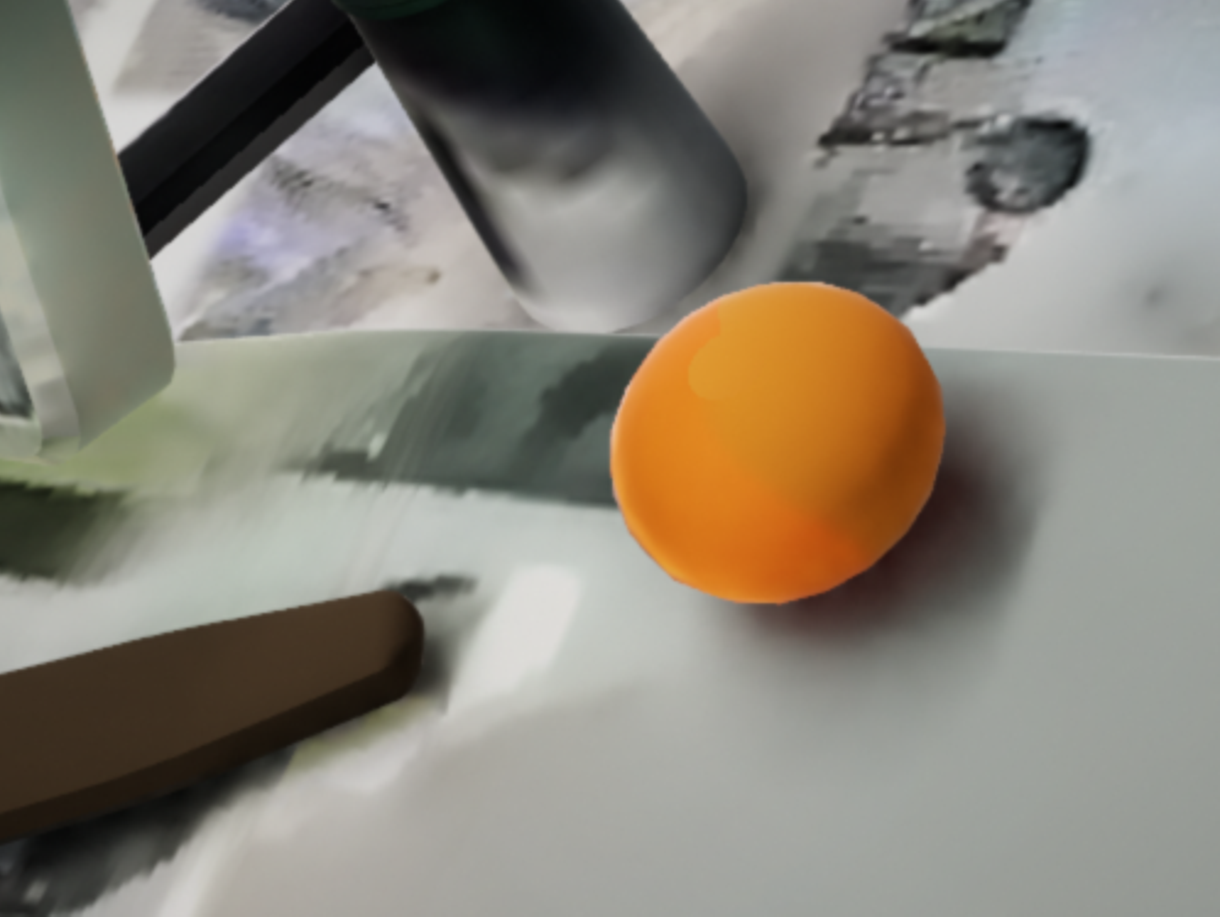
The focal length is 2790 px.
How wide should I open the fingers to get around the orange ball, in meters? Just the number.
Answer:
0.033
